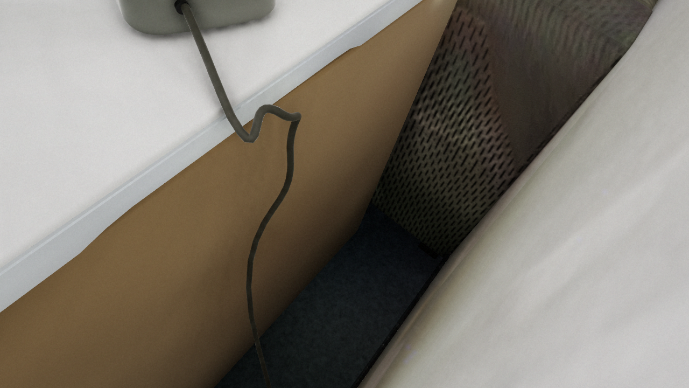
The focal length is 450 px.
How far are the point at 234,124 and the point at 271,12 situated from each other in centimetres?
11.0

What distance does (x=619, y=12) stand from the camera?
1.722 feet

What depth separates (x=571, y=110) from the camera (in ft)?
1.900

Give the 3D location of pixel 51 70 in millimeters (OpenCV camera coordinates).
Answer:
(-174, -73, 264)

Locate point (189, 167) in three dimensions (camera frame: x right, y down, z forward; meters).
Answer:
(-0.101, -0.017, 0.291)

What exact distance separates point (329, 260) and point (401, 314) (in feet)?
0.625

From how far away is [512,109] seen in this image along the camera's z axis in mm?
632

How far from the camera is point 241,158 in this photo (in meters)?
0.341

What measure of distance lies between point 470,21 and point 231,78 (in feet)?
1.372

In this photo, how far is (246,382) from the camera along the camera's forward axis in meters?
0.815

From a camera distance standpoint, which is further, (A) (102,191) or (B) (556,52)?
(B) (556,52)

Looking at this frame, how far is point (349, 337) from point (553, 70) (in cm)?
60.9

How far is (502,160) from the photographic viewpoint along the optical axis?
0.698 metres

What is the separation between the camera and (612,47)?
506 mm

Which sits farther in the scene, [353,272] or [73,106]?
[353,272]

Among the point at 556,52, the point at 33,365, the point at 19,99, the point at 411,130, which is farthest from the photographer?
the point at 411,130

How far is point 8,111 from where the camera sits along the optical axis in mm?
243
